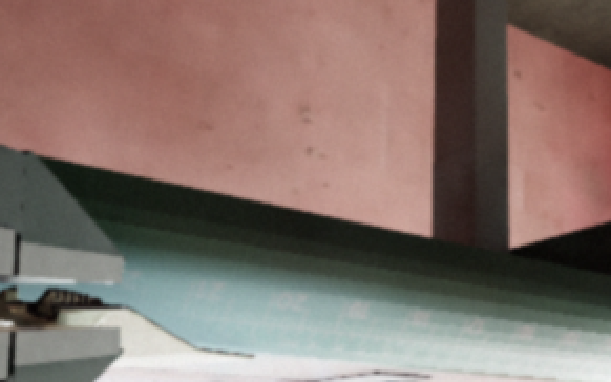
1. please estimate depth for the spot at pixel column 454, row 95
61.5 cm
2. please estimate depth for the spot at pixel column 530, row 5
129.7 cm
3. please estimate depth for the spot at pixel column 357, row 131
113.4 cm
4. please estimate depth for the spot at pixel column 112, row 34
99.4 cm
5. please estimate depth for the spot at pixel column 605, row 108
144.3 cm
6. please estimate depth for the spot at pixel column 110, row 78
97.6 cm
